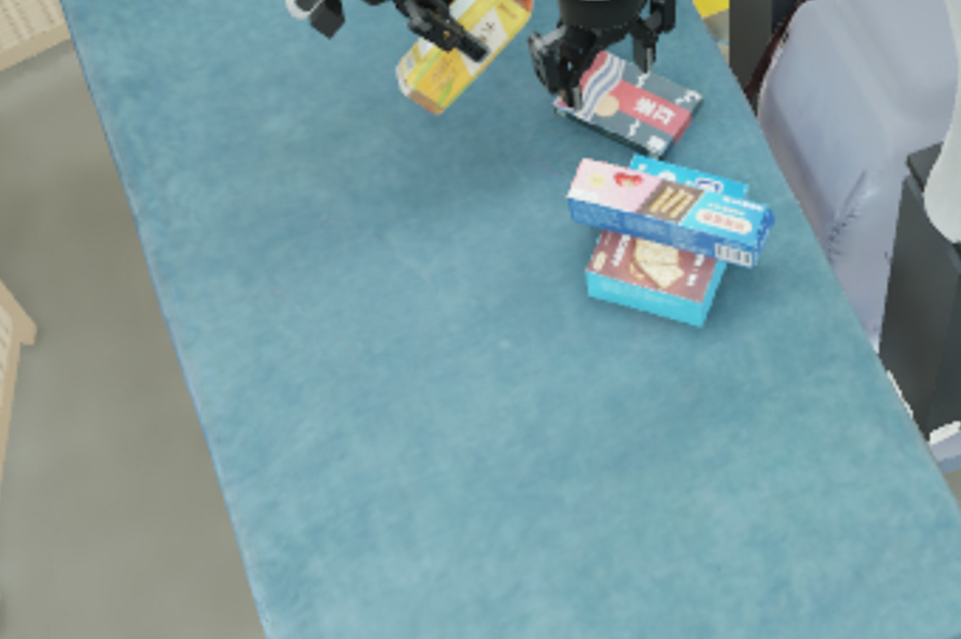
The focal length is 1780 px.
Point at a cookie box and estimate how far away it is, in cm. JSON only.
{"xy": [643, 272], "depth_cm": 191.6}
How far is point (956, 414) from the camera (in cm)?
231.1
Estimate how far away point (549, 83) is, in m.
1.541
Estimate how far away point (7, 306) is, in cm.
278.7
